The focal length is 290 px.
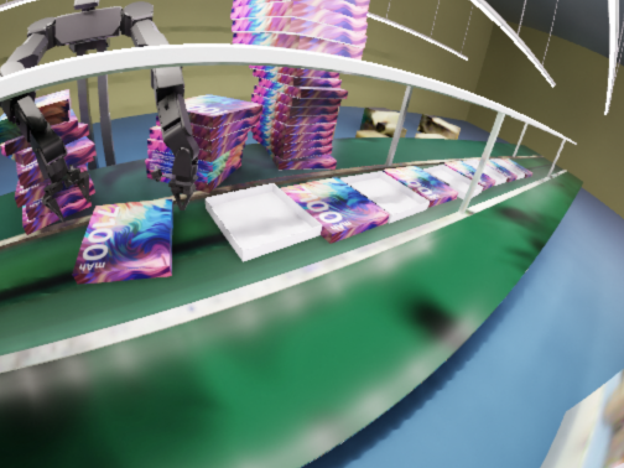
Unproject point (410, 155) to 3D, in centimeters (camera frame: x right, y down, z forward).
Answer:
(59.1, -47.5, 161.5)

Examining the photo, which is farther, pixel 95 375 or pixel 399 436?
pixel 399 436

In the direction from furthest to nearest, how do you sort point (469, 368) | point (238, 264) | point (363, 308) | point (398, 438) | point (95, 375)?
point (469, 368)
point (398, 438)
point (238, 264)
point (363, 308)
point (95, 375)

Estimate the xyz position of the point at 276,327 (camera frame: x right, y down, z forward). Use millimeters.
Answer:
(-72, 189, 557)

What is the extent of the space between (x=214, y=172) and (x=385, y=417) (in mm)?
1222

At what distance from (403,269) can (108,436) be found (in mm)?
781

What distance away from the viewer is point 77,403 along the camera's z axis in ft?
1.062

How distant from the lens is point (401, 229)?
0.948 m

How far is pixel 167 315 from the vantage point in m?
0.523

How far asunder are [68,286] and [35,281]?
0.420 ft

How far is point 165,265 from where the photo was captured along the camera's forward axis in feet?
1.981

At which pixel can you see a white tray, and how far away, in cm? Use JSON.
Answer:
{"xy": [269, 222], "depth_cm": 86.1}

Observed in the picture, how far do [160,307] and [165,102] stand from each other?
56.2 centimetres

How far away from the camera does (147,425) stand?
342 mm

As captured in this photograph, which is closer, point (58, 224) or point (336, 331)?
point (336, 331)

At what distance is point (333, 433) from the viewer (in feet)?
1.292

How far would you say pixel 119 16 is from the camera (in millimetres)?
659

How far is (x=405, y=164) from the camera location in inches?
57.69

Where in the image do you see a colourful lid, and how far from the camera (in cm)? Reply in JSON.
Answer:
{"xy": [411, 175], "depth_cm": 128.3}
